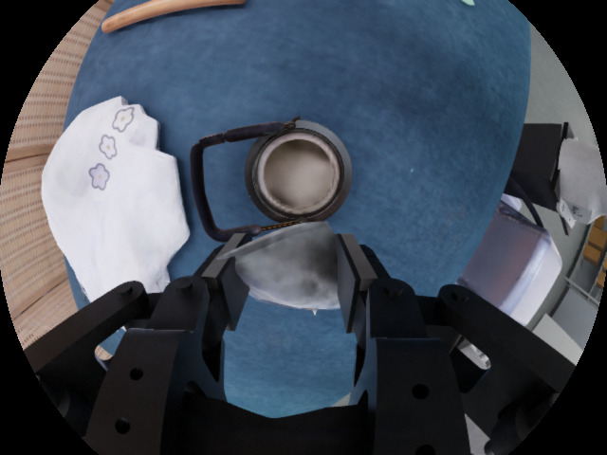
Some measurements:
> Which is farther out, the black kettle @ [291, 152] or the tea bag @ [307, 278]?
black kettle
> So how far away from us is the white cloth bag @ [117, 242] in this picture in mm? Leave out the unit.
180
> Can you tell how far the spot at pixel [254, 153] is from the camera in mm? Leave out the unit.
143
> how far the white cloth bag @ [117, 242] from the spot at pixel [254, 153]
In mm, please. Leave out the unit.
201
